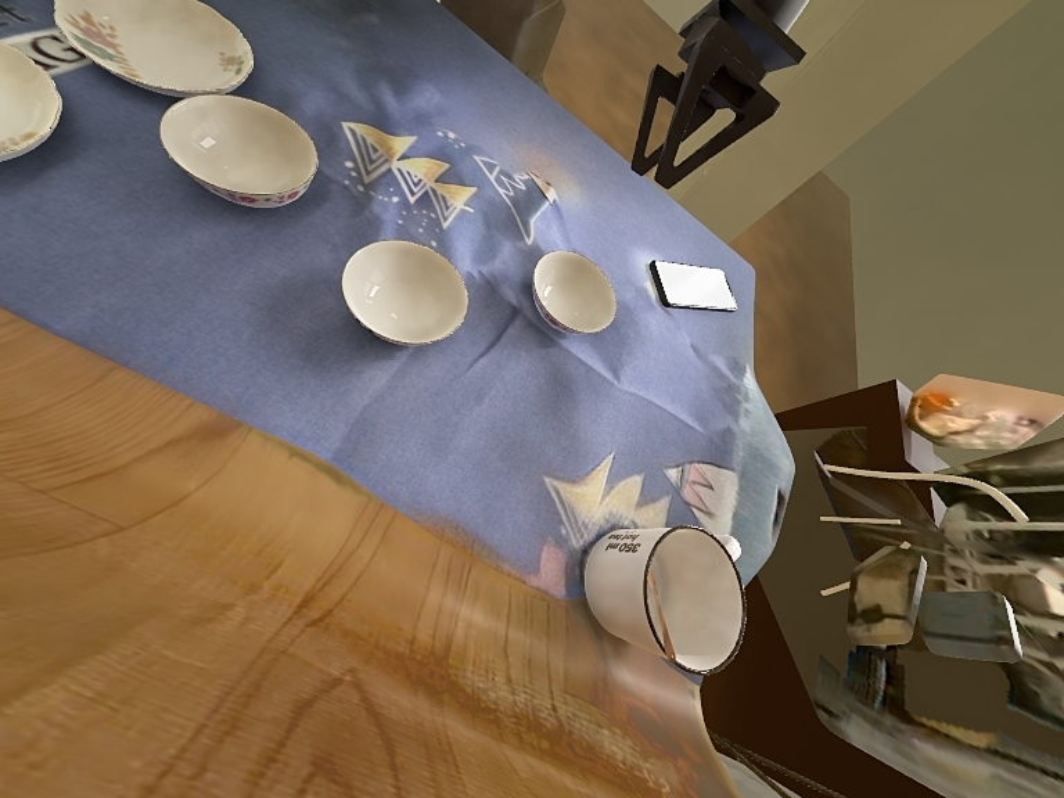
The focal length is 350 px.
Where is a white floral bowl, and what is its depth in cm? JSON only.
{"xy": [417, 299], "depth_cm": 30.4}
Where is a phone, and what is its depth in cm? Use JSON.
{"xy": [683, 283], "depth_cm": 46.2}
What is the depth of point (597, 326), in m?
0.352
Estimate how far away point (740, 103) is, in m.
0.239
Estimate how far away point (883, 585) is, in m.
0.350
